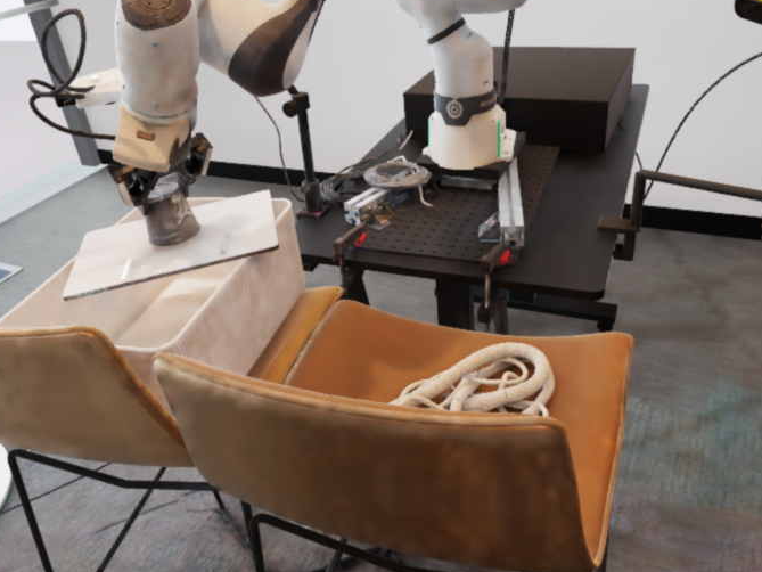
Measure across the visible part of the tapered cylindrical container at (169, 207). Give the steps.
True size ≈ 9.4 cm
Edges: (165, 182), (176, 244)
Size in the image = √((176 − 165)² + (244 − 182)²) = 63 px
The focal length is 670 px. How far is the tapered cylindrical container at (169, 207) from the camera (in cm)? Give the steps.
Distance = focal length × true size / size in the image = 670 × 9.4 / 63 = 100.0 cm
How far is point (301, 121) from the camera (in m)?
1.257
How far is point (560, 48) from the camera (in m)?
1.801
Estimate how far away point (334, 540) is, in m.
0.801
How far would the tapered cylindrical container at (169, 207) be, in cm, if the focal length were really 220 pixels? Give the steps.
Distance = focal length × true size / size in the image = 220 × 9.4 / 63 = 32.8 cm
